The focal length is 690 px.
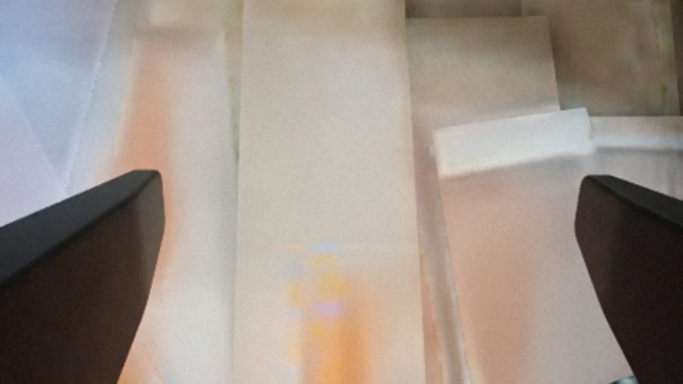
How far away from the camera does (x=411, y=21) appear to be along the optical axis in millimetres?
193

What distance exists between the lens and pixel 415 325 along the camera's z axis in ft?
0.573

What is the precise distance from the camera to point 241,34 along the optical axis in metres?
0.190

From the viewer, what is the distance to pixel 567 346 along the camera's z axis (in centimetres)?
17.9

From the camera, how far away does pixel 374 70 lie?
0.609 ft

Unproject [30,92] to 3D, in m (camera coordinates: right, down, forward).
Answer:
(-0.085, -0.027, 0.182)

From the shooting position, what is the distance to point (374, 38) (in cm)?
18.7

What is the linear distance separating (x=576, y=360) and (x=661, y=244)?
0.330 feet

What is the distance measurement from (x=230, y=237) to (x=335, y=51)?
5.7 centimetres

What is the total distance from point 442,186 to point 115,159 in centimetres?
8.7

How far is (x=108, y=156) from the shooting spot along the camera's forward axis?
0.184 meters

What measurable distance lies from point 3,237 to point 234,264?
10.7cm

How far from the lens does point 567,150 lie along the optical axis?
0.614 feet

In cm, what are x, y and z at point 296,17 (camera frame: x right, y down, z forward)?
(-1.3, -4.9, 18.8)
